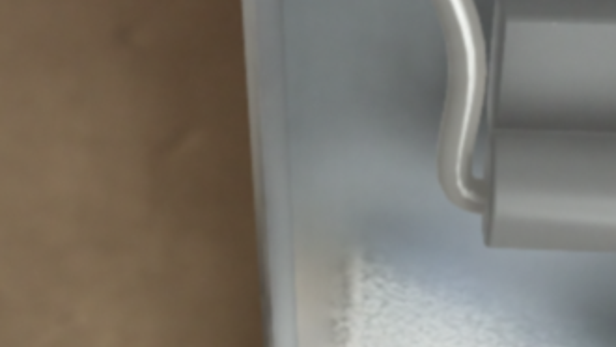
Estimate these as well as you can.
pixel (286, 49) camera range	19 cm.
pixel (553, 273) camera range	22 cm.
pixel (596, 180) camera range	17 cm.
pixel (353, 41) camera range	19 cm.
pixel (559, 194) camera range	17 cm.
